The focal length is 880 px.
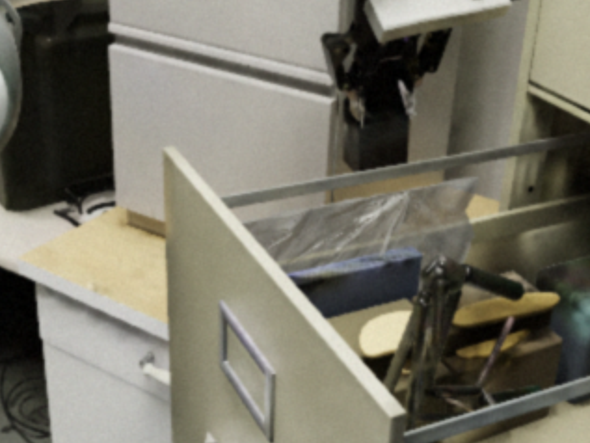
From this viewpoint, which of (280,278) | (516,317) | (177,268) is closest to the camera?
(280,278)

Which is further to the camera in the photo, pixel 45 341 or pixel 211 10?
pixel 45 341

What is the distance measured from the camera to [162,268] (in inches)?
53.72

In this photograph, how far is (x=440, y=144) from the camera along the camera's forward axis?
5.191ft

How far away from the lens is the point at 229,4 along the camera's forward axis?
1176 mm

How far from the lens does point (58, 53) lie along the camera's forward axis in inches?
69.94

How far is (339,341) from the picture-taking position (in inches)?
19.12

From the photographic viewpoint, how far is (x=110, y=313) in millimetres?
1301

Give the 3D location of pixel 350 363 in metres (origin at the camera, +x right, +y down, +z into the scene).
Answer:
(0.029, 0.074, 0.469)

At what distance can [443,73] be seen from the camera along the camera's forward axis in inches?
58.93

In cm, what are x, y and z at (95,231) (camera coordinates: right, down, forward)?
(-32.2, 1.5, 145.9)

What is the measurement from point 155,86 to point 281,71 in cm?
22.6

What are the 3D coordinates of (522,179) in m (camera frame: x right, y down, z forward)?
(0.235, -0.043, 0.906)

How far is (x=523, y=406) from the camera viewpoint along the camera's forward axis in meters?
0.529

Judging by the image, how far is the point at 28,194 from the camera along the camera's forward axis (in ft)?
6.184

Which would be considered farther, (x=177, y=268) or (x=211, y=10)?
(x=211, y=10)

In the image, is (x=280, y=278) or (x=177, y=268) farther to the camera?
(x=177, y=268)

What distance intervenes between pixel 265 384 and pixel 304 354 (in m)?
0.079

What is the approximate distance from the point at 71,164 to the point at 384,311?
123.8cm

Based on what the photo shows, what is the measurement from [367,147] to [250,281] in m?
0.431

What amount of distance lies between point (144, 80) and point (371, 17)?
591 mm

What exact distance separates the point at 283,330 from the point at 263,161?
28.46 inches

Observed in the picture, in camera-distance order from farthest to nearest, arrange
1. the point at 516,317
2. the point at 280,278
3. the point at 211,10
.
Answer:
the point at 211,10 > the point at 516,317 > the point at 280,278
